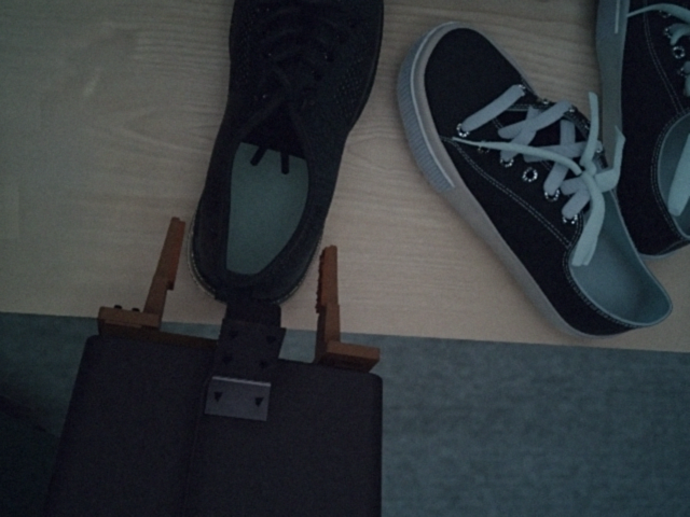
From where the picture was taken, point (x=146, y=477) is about 11.7 in away.
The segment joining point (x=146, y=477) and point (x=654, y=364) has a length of 52.1 in.
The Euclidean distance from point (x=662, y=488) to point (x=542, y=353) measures 14.5 in.
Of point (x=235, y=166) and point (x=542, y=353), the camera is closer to point (x=235, y=166).
